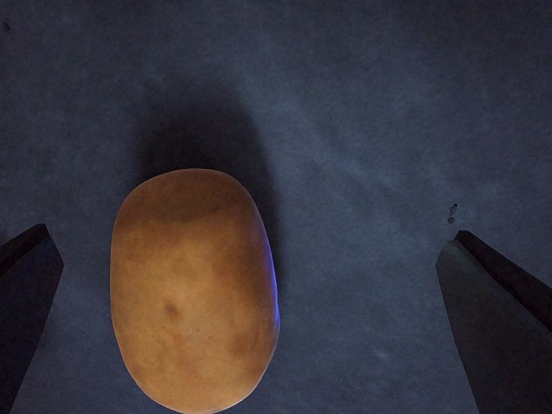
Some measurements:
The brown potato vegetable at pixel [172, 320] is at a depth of 14.5 centimetres.
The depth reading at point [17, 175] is 20.2 centimetres.
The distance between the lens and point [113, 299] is 15.5 centimetres.
